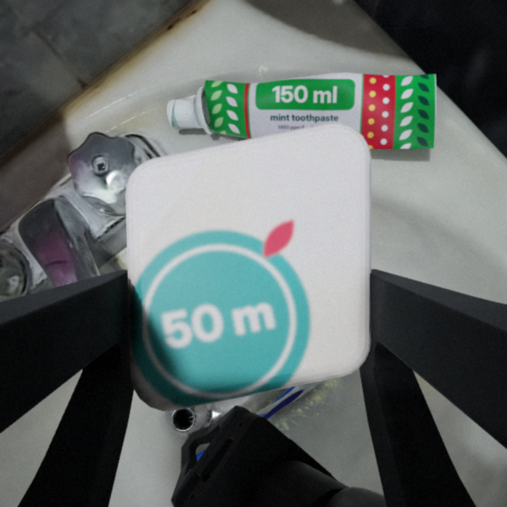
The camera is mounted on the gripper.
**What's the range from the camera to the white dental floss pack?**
approx. 8.0 centimeters

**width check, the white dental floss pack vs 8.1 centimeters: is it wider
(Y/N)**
N

